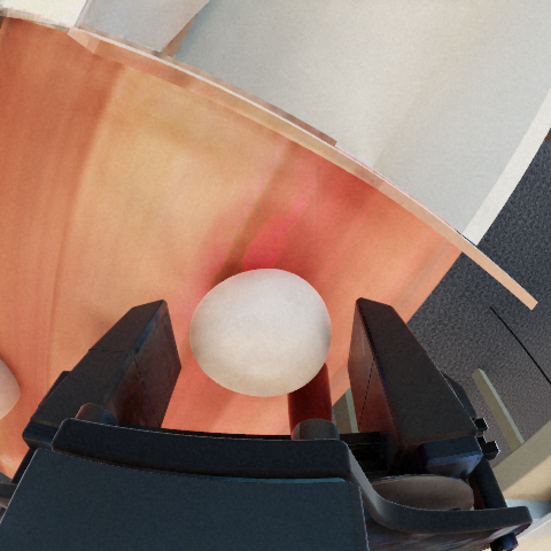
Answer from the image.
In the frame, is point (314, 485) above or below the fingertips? below
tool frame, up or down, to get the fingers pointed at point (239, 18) up
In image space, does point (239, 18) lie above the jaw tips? yes
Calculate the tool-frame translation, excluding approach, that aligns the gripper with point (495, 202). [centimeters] 7.8 cm right, 3.7 cm up
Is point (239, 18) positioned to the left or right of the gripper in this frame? left
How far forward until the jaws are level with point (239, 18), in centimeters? approx. 15.6 cm
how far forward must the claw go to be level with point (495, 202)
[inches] approx. 0.9 in
